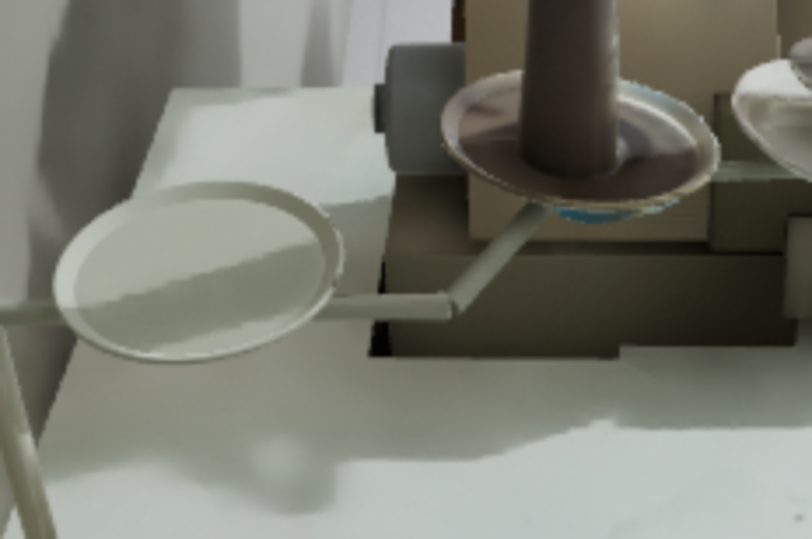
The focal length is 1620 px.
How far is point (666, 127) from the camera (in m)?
0.694
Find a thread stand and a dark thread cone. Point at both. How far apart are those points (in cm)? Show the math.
Thread stand: at (239, 281), depth: about 64.1 cm
Dark thread cone: at (568, 33), depth: about 61.7 cm
Difference across the image: about 16.0 cm
Depth difference = 64.1 - 61.7 = 2.4 cm
Distance = sqrt(difference across the image^2 + depth difference^2) = sqrt(16.0^2 + 2.4^2) = 16.2 cm
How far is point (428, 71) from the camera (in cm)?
86.0
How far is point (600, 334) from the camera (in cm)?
87.2
